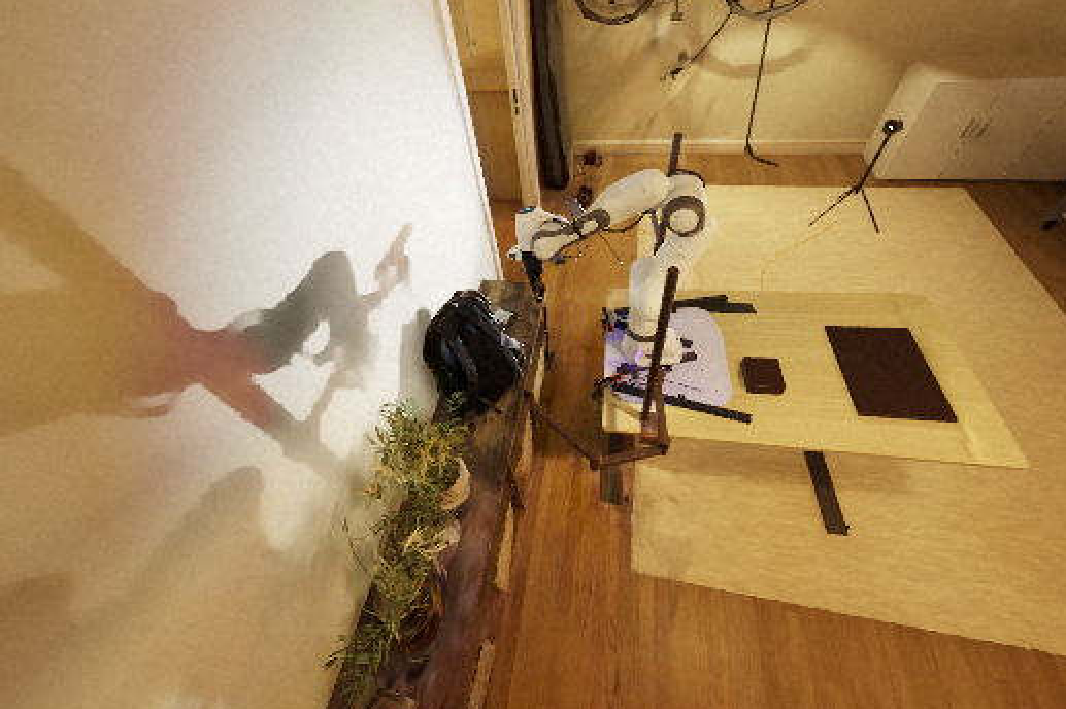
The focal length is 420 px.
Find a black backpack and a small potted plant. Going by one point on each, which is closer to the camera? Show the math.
Black backpack: pixel (485, 376), depth ≈ 164.7 cm
Small potted plant: pixel (382, 598), depth ≈ 124.6 cm
Compare the depths: 124.6 < 164.7
Answer: small potted plant
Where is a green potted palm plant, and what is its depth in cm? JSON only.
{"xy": [440, 450], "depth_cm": 119.3}
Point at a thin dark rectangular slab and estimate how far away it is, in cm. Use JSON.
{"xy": [873, 353], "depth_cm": 149.1}
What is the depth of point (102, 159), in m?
0.579
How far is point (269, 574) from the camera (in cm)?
93.6
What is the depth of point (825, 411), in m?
1.403
